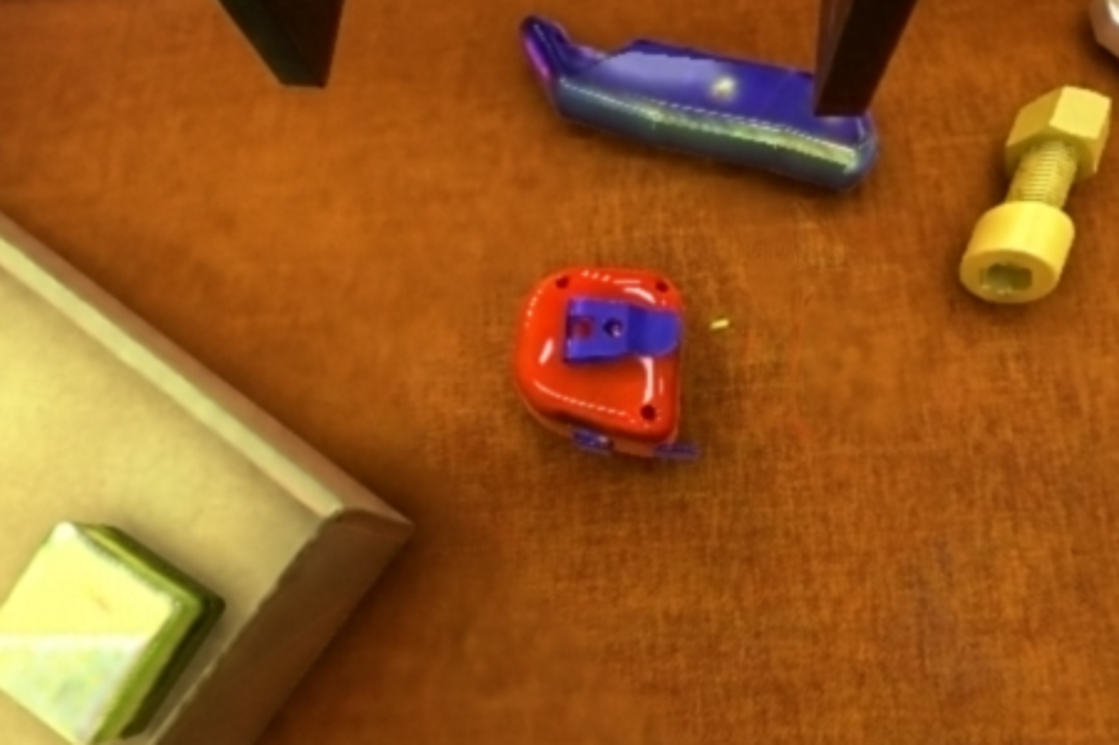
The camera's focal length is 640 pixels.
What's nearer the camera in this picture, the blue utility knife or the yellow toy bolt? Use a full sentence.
When the blue utility knife and the yellow toy bolt are compared by distance to the camera, the closer is the yellow toy bolt.
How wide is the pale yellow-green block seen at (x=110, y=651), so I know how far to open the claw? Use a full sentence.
The pale yellow-green block seen at (x=110, y=651) is roughly 2.2 inches across.
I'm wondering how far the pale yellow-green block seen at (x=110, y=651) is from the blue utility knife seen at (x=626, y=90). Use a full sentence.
As the crow flies, the blue utility knife seen at (x=626, y=90) to the pale yellow-green block seen at (x=110, y=651) is 9.9 inches.
